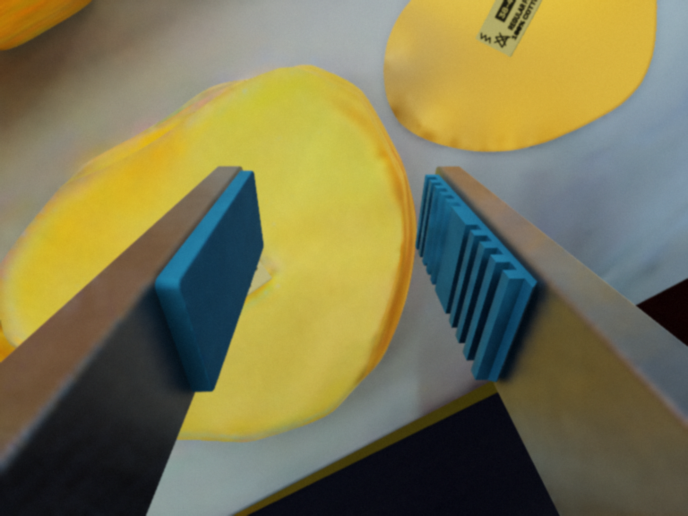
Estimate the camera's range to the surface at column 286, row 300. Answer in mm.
157 mm
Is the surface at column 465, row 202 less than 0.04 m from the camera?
no
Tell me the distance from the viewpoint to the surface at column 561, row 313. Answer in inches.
1.5 in
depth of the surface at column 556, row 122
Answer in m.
0.222 m
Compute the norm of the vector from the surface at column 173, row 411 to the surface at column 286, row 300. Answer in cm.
11.3 cm
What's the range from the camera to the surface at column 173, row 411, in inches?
1.7 in
